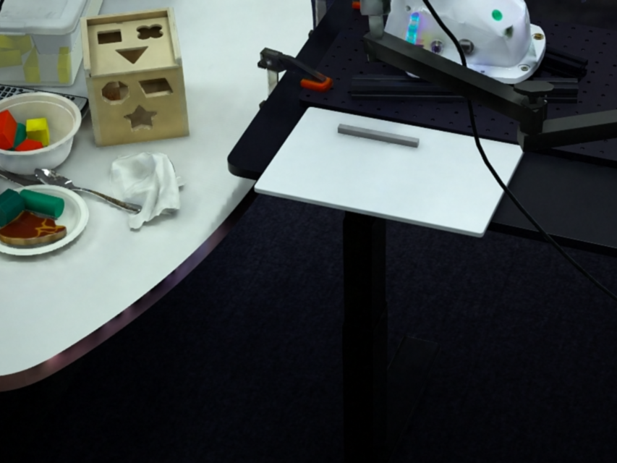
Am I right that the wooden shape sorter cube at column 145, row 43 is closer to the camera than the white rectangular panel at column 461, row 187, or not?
no

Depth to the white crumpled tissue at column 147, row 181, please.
~226cm

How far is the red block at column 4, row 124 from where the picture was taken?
~231cm

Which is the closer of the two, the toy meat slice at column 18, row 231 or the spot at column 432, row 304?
the toy meat slice at column 18, row 231

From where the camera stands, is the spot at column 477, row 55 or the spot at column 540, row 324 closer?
the spot at column 477, row 55

